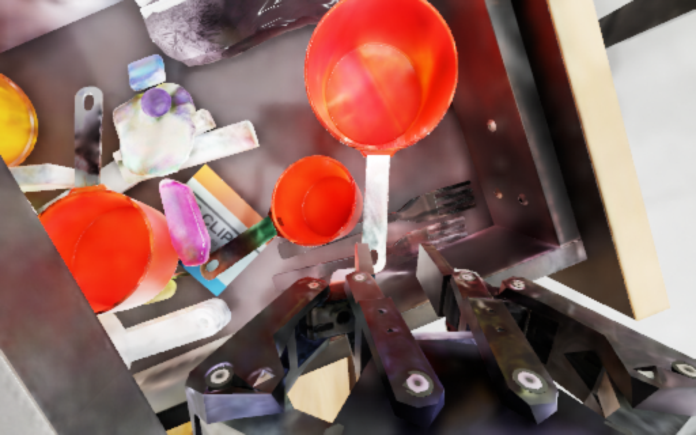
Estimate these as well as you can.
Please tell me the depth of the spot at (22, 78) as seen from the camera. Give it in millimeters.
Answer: About 214 millimetres.
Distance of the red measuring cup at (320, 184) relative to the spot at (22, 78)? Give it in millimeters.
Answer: About 220 millimetres.
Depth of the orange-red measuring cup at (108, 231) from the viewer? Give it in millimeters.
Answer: About 209 millimetres.
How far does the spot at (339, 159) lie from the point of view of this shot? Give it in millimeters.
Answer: About 233 millimetres.
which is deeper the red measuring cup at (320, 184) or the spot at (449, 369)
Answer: The red measuring cup at (320, 184).
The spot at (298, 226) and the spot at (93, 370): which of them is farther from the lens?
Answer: The spot at (298, 226).
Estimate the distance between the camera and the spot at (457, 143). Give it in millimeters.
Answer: About 236 millimetres.
